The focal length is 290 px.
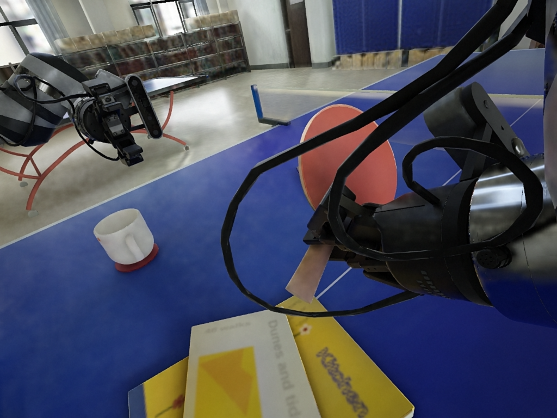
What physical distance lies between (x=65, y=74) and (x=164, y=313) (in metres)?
0.48

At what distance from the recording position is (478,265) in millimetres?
139

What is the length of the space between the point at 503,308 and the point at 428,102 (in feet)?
0.38

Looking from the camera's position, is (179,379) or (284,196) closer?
(179,379)

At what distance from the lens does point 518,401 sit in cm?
29.0

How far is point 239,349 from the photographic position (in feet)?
1.17

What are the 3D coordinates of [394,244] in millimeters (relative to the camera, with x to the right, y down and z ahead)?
(76, 23, 189)

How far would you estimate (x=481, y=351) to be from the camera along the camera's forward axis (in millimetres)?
335

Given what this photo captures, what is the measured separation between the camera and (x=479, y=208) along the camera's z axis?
14.0 cm

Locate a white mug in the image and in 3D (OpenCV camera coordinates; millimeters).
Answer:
[126, 232], at (-288, 45, 545)

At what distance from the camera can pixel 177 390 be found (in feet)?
1.12

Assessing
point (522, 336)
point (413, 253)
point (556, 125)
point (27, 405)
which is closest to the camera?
point (556, 125)

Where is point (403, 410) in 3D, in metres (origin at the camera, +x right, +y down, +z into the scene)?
(0.124, 0.199, 0.285)

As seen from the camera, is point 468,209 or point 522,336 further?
point 522,336

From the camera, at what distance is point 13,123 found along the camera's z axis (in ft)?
1.70

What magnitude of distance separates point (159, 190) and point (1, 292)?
1.396 ft

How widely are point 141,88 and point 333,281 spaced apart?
49.5 cm

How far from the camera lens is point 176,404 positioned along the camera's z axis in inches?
12.94
